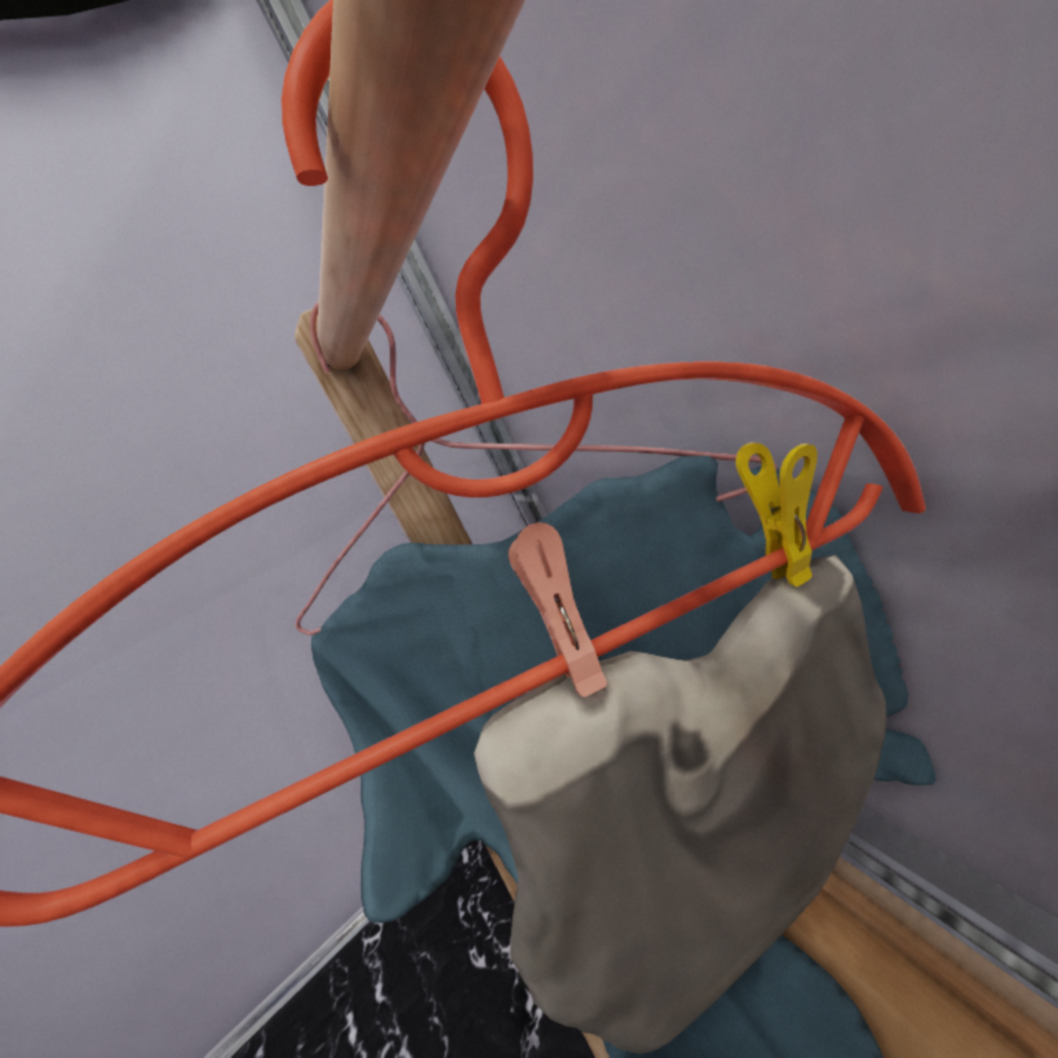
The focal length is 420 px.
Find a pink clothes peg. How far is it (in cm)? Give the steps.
Pixel: (526, 554)
Edges: (524, 529), (603, 687)
Span in the image = √((603 - 524)² + (687 - 529)²) = 177 px
Physical span ≈ 6.3 cm
Distance = focal length · physical span / span in the image = 420 · 6.3 / 177 = 14.9 cm
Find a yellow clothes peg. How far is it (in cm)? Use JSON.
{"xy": [785, 532], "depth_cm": 17.2}
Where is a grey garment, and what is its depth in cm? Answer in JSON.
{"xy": [668, 773], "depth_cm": 17.3}
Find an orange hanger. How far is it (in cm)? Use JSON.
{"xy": [883, 447], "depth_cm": 18.8}
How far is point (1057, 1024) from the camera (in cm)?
23.5
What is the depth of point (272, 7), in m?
0.381
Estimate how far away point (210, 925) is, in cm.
47.6
